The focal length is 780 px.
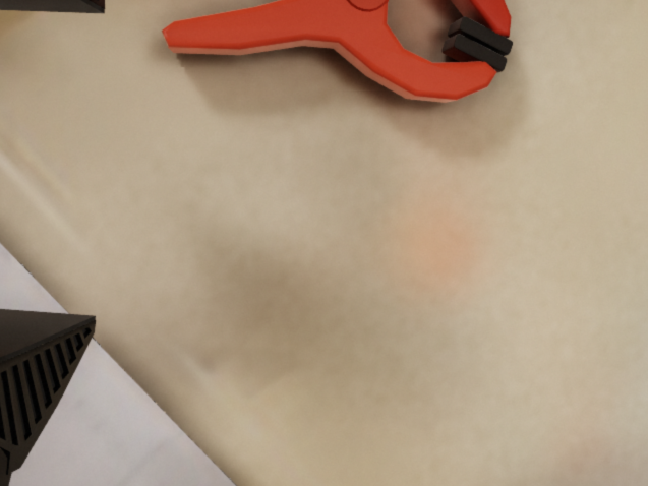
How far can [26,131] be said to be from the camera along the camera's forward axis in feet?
0.81

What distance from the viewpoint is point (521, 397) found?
30.0cm

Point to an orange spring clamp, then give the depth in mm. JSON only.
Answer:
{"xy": [368, 37], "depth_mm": 254}

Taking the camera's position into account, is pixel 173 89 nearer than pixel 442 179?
Yes

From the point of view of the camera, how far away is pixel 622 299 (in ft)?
1.01

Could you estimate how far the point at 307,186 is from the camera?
27.2 cm

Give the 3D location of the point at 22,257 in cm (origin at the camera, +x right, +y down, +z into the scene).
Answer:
(-9.6, 0.5, 24.8)

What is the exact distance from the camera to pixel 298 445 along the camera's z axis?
0.909 feet

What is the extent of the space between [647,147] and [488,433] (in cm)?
12.9

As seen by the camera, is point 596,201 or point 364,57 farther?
point 596,201

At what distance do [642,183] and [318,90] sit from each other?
5.39 inches

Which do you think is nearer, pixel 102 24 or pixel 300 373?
pixel 102 24

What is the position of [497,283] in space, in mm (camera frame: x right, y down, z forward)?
(66, 15, 294)

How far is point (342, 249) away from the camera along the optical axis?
0.28 m

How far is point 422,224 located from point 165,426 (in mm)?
115

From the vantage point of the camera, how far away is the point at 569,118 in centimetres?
29.7

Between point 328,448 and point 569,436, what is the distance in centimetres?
9.9

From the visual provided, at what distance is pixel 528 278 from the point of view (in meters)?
0.30
